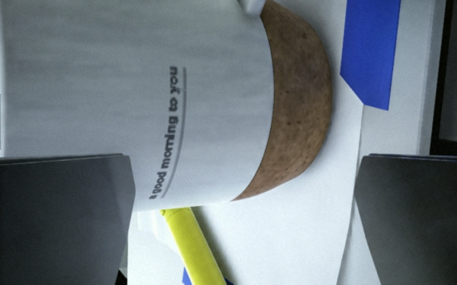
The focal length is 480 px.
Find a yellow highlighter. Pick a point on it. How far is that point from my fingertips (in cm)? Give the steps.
Where the fingertips would meet: at (244, 171), depth ≈ 10.6 cm
Yellow highlighter: at (200, 250), depth ≈ 26.2 cm
Forward = object depth - fingertip depth = 26.2 - 10.6 = 15.6 cm
Right of the fingertips ≈ -1.9 cm
Down from the fingertips ≈ 5.2 cm
Total distance = sqrt(forward^2 + right^2 + down^2) = sqrt(15.6^2 + (-1.9)^2 + 5.2^2) = 16.6 cm
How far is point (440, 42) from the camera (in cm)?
15.0
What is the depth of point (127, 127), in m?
0.137
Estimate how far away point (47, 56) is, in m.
0.124
